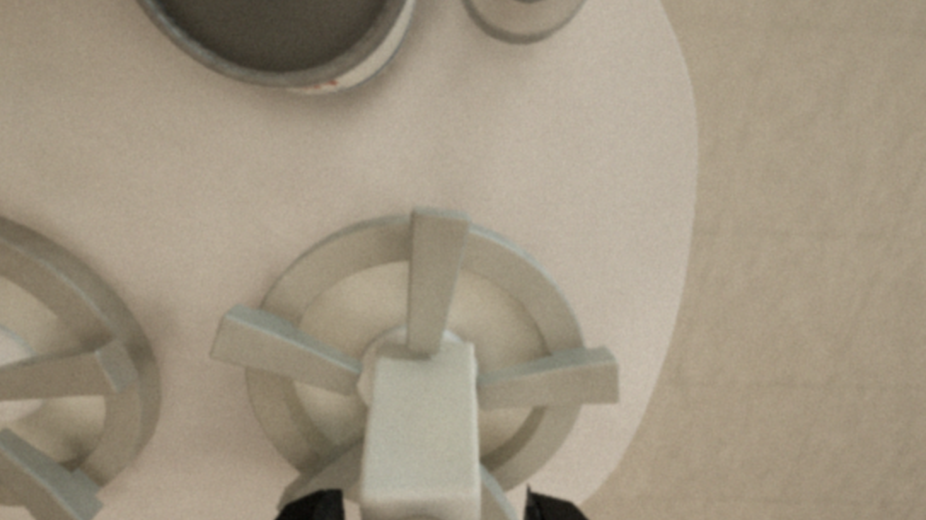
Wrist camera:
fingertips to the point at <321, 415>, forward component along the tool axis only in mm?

That'd be 60mm.

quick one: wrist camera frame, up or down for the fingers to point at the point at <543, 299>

Nudge it up.

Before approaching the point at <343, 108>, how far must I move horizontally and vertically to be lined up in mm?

You'd go 28mm left and 100mm up.

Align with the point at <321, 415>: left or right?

I'd say left.

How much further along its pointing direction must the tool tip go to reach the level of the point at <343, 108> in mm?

I'd say 60mm.

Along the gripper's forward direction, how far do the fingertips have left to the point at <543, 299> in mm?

Approximately 50mm.

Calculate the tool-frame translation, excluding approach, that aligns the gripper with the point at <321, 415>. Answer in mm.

It's 47mm left and 19mm down in the gripper's frame.

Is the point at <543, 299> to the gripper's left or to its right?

Right, I think.

